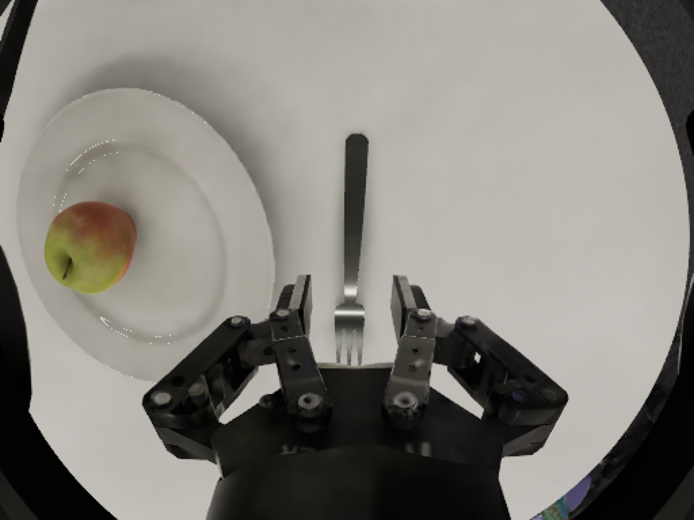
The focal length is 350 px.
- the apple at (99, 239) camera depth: 18.7 centimeters
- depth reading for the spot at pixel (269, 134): 22.8 centimeters
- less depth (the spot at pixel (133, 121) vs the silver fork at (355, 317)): the spot at pixel (133, 121)
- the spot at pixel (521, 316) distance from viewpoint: 29.3 centimeters
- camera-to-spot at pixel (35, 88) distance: 19.5 centimeters
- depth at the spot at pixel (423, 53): 20.7 centimeters
